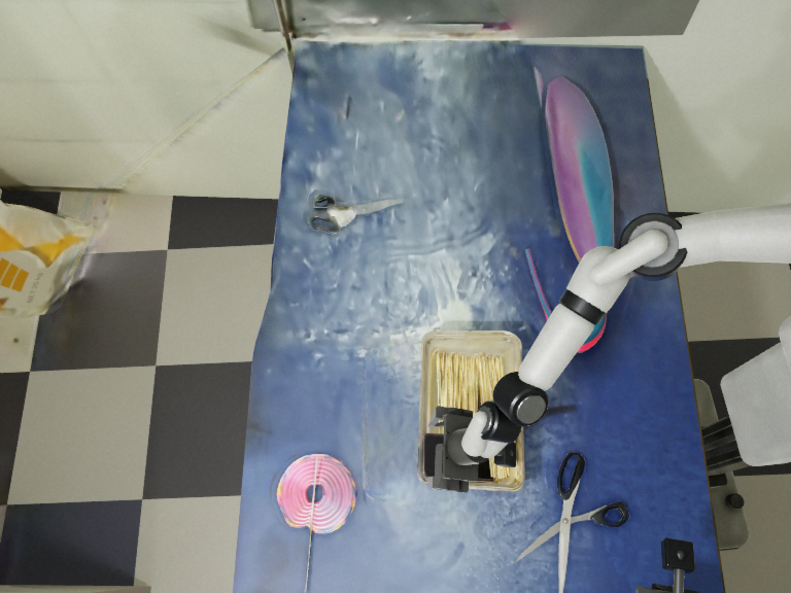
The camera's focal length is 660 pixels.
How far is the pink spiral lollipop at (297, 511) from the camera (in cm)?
125.8
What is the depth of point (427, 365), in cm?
124.8
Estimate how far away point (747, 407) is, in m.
1.136
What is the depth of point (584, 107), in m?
1.487
